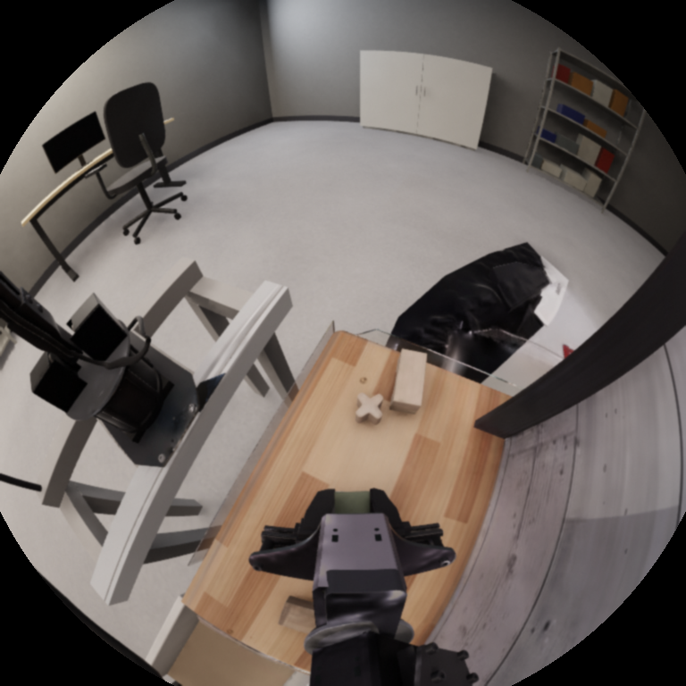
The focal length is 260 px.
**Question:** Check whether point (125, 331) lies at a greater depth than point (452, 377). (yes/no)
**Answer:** No

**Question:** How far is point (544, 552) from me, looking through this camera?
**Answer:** Approximately 9.6 cm

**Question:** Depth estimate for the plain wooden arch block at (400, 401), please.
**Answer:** Approximately 24.4 cm

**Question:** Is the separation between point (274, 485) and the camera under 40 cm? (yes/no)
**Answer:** Yes

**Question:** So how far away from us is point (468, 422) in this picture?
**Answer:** Approximately 25.6 cm

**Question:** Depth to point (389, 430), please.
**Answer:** Approximately 25.6 cm

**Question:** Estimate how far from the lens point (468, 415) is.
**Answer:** Approximately 26.0 cm

